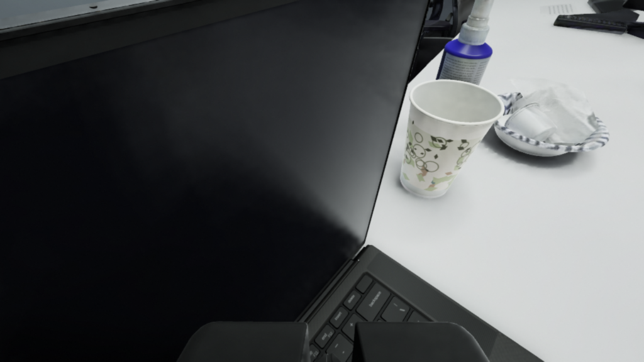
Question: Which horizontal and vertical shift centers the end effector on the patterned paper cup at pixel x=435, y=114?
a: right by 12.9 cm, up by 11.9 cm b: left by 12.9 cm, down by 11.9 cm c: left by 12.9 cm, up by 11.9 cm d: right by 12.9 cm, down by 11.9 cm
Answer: a

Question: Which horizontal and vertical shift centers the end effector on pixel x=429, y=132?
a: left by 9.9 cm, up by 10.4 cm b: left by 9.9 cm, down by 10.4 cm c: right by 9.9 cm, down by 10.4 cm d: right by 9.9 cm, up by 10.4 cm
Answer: d

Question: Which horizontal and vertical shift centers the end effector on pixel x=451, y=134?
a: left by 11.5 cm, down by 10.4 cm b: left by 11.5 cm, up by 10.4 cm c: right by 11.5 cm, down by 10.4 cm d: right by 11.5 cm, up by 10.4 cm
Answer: d

